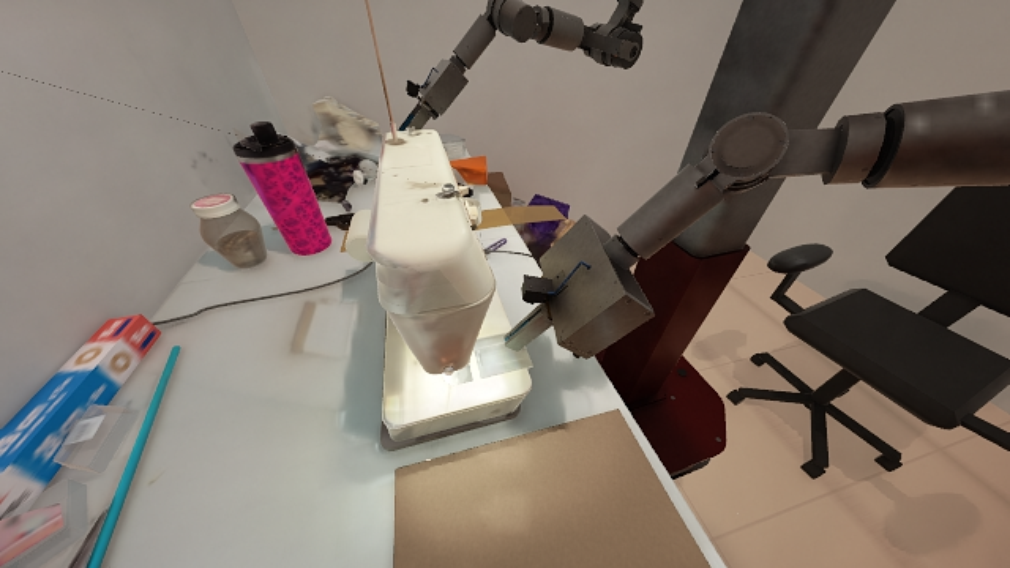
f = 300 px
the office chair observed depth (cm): 84.7
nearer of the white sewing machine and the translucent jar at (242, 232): white sewing machine
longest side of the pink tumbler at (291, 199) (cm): 21.6
